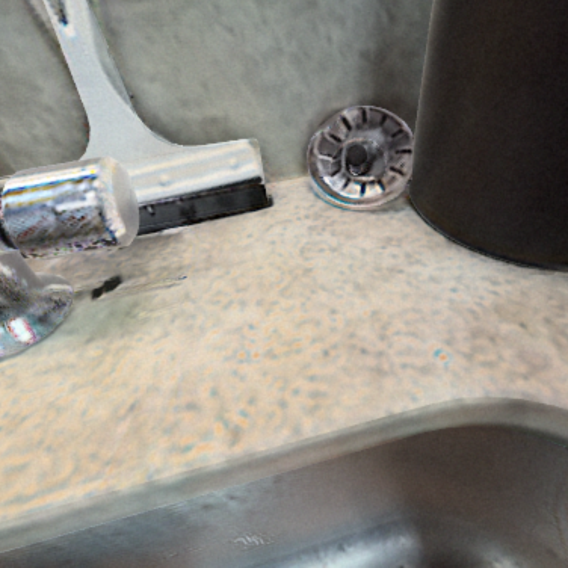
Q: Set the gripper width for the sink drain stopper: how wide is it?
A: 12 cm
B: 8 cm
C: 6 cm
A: C
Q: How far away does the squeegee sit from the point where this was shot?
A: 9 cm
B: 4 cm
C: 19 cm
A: C
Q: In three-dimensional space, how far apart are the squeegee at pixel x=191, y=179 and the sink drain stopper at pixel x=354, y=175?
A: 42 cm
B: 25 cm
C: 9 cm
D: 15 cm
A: C
